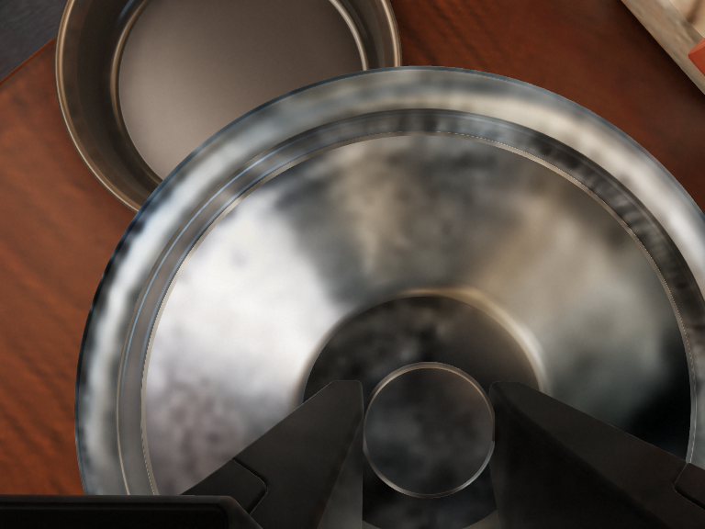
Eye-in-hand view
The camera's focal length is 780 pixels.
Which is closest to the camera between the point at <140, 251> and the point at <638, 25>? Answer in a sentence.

The point at <140, 251> sits closer.

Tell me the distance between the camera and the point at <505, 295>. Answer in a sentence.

I'd say 11.2 cm.

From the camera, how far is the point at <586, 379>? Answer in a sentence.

That's 11.3 cm.

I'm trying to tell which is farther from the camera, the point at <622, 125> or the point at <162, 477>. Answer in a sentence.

It's the point at <622, 125>.

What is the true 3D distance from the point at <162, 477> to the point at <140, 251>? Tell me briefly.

approx 3.4 cm

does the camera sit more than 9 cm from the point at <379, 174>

Yes

